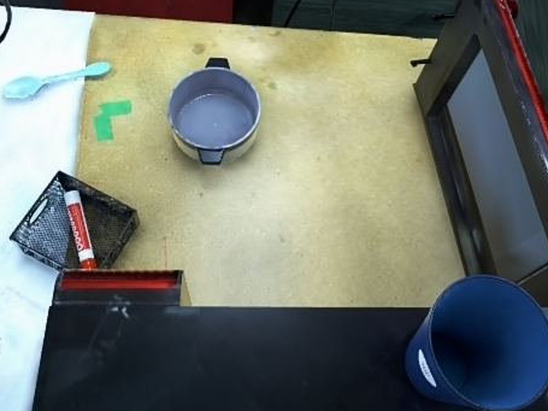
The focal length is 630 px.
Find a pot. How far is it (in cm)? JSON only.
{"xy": [217, 123], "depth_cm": 90.6}
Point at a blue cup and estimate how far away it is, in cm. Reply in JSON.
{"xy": [501, 329], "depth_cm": 46.9}
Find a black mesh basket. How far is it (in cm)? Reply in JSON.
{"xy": [47, 262], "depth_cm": 76.7}
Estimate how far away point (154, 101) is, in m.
0.916
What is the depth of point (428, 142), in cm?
93.4
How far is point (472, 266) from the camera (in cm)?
82.0
